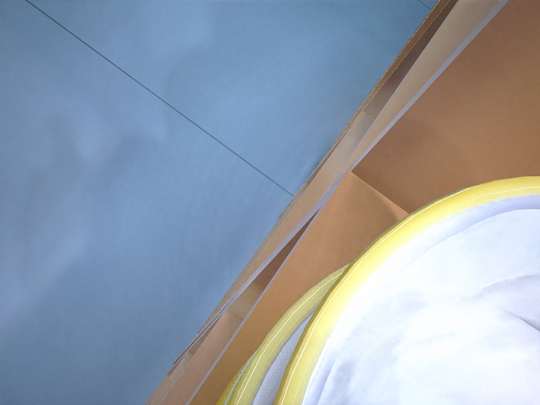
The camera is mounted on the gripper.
Operator: Which of the surface at x=411, y=303 and the surface at x=505, y=298 is the camera farther from? Reply in plain English.
Robot: Between the surface at x=411, y=303 and the surface at x=505, y=298, the more distant from the lens is the surface at x=505, y=298.
Operator: Answer this for the image: the surface at x=485, y=200 closer to the camera than the surface at x=524, y=344?
Robot: Yes.
Operator: Which object has the greater depth, the surface at x=337, y=308 or the surface at x=468, y=286? Reply in plain English.
Robot: From the camera's viewpoint, the farther of the surface at x=337, y=308 and the surface at x=468, y=286 is the surface at x=468, y=286.
Operator: Can you estimate how far the surface at x=505, y=298 is from the surface at x=337, y=308? Measure in m. Reply in plain English.
Robot: The surface at x=337, y=308 and the surface at x=505, y=298 sit about 0.063 m from each other.
Operator: Along the viewing direction, how far away is the surface at x=533, y=374? Measure in m. Reply in plain English.
Robot: From the lens, the surface at x=533, y=374 is about 0.156 m away.
